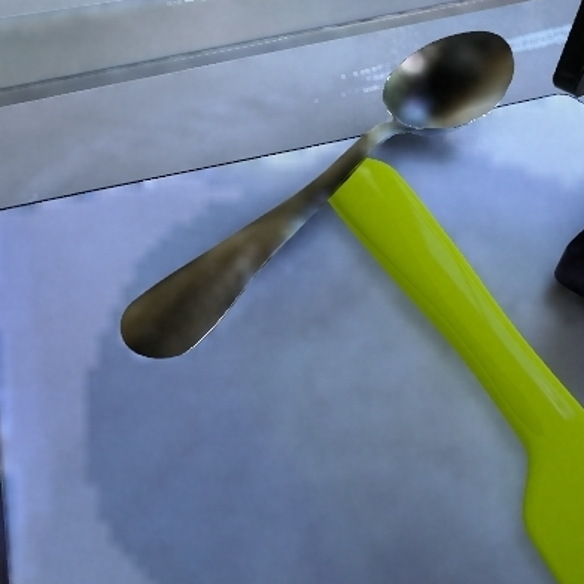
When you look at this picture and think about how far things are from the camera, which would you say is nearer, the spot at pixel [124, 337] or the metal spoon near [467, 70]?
The spot at pixel [124, 337].
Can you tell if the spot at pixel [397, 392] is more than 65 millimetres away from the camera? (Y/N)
Y.
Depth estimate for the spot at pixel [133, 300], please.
Around 119 millimetres.
